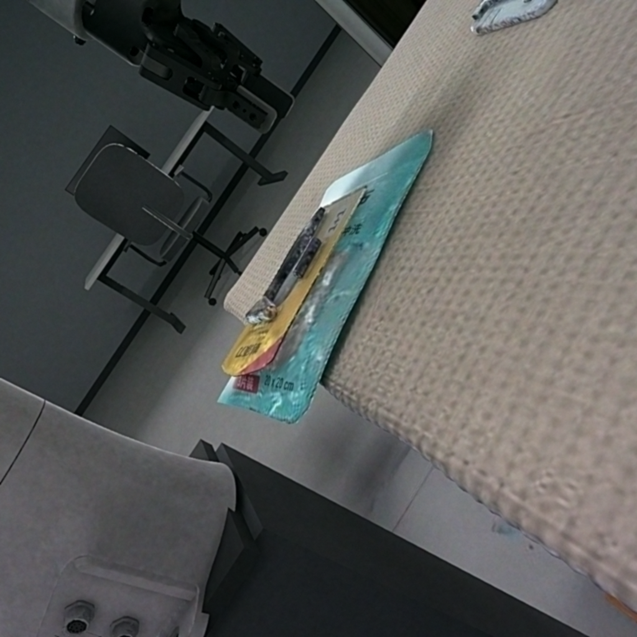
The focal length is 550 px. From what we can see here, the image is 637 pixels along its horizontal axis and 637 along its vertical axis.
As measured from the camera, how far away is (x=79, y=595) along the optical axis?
32.5cm

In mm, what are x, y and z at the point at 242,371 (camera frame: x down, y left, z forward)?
(42, 61, 445)

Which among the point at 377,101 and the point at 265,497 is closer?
the point at 265,497

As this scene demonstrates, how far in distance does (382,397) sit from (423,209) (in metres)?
0.161

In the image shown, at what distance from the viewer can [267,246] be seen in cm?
70.2

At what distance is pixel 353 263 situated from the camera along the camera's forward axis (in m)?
0.435

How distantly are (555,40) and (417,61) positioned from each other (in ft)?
0.841

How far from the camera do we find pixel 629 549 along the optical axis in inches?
6.85

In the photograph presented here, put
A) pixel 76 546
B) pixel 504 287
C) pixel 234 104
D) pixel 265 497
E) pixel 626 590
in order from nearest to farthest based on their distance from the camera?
pixel 626 590
pixel 504 287
pixel 76 546
pixel 265 497
pixel 234 104

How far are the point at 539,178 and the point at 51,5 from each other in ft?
1.303

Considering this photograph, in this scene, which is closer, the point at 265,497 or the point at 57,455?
the point at 57,455

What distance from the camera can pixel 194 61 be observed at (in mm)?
448

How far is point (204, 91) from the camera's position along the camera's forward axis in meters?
0.431

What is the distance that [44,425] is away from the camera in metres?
0.344

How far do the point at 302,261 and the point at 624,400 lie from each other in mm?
300

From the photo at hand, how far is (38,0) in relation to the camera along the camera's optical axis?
0.443 metres

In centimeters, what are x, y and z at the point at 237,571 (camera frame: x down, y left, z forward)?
(15.5, 5.0, 33.7)

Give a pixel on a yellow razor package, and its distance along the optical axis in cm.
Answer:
[274,320], 45.9 cm
